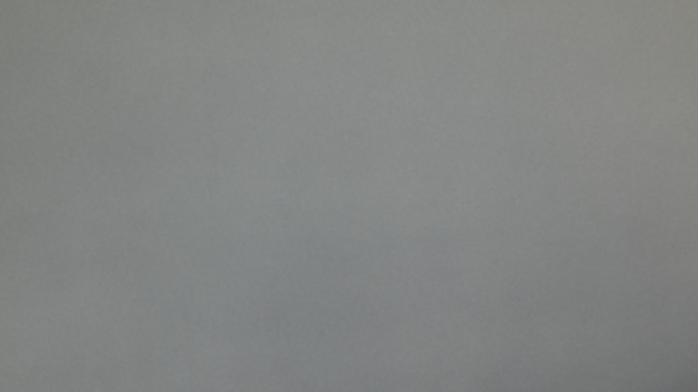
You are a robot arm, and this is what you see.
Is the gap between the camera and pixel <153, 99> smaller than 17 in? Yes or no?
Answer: Yes.
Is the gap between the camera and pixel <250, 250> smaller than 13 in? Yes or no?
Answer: Yes.
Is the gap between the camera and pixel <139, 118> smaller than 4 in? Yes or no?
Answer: No.
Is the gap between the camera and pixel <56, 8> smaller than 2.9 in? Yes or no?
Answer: No.
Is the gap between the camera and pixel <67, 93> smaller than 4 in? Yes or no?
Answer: No.
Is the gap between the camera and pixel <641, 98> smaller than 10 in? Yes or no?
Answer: Yes.
